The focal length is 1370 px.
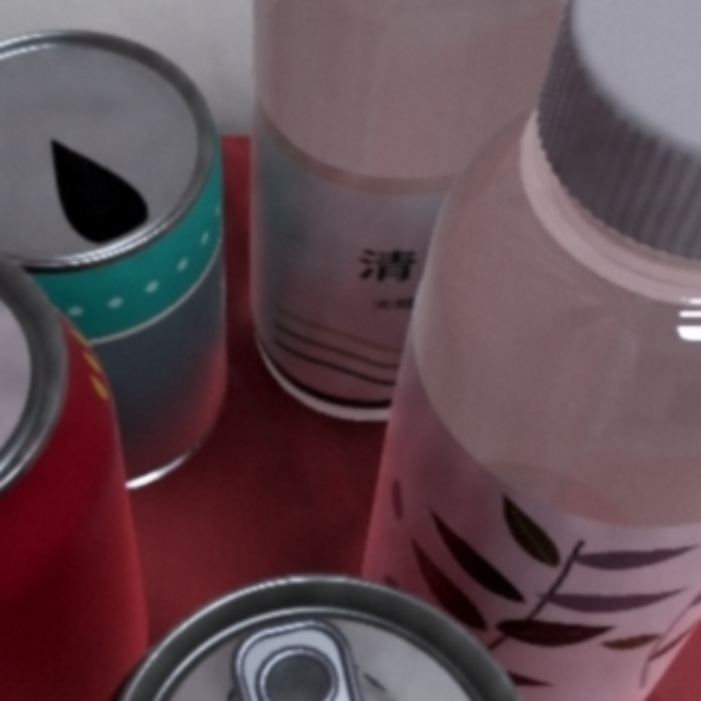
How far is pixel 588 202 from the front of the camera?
0.167 metres

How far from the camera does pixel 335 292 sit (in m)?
0.285

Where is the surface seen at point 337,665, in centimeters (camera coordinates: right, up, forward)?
(-0.2, -4.2, 18.0)

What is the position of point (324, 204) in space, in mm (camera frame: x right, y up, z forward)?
(-5, 28, 264)

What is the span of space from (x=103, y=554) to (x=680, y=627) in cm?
9.9

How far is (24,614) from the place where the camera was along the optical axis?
0.210 m

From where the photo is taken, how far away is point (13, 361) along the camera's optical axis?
206 mm

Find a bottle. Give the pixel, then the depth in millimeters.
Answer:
(524,386), 184 millimeters

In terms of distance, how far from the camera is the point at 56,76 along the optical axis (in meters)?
0.274

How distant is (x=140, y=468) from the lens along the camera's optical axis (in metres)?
0.312

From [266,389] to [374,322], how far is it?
0.055 metres

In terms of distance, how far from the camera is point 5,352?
0.679ft

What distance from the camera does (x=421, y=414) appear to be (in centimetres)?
21.3
